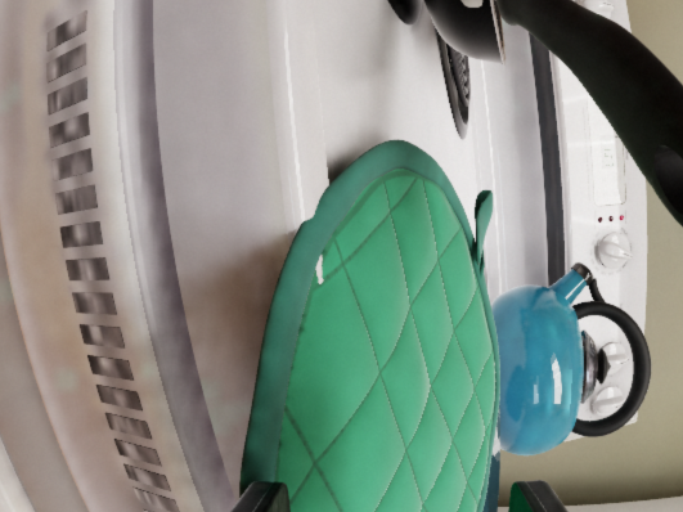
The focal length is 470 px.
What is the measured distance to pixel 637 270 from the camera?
22.52 inches

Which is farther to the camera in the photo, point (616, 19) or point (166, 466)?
point (616, 19)

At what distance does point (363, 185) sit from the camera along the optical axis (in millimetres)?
126

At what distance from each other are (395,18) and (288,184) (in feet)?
0.50

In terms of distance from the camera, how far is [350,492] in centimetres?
11.1

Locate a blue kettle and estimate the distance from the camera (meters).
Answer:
[521, 314], 0.453 meters

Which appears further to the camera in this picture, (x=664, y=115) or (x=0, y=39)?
(x=0, y=39)

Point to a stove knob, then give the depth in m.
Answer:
(611, 256), 0.553 m

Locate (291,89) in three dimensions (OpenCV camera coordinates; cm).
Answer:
(-1.1, -3.6, 9.8)

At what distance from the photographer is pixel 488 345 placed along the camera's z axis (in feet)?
0.75

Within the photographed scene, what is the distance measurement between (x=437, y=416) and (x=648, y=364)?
16.55 inches

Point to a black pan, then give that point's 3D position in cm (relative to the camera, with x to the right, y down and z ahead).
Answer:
(629,68), at (7.1, -4.8, 9.7)

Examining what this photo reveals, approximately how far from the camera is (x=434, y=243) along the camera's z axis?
0.18m

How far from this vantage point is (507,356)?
436 mm

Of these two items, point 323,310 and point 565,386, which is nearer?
point 323,310

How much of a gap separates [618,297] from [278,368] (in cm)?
63.1

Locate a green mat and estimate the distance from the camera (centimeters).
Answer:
(355, 470), 11.3 centimeters

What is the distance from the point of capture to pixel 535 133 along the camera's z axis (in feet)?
1.99

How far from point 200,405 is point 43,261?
0.07 m

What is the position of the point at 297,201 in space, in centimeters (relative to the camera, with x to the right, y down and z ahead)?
(-1.0, -1.2, 10.2)

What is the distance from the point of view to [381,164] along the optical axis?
136mm
